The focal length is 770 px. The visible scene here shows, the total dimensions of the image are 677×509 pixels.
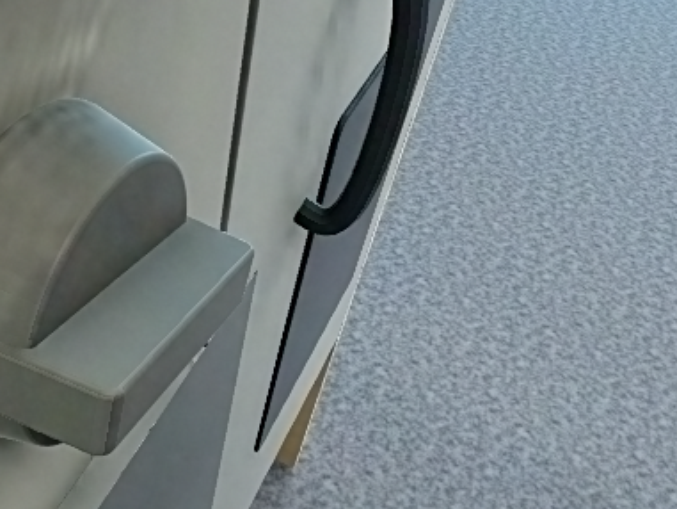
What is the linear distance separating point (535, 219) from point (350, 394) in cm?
42.3

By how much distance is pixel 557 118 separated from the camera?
1.30m

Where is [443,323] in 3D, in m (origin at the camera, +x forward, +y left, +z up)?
(0.922, -0.120, -0.082)

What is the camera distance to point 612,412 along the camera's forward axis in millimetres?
878

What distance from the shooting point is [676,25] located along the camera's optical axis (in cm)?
161.9

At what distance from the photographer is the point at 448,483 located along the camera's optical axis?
2.504 ft

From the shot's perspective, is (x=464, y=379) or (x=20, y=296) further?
(x=464, y=379)

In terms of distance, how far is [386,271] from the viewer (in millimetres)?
966

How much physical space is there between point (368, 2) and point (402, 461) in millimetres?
611

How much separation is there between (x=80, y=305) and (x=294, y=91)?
115mm

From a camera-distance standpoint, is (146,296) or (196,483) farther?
(196,483)

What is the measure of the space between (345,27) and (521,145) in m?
1.05

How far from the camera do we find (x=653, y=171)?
1.24 m

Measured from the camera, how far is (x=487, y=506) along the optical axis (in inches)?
29.69

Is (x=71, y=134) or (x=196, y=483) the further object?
(x=196, y=483)

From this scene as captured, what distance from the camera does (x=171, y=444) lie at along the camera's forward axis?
17.2 cm

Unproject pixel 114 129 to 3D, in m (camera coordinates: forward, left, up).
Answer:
(0.085, 0.025, 0.014)
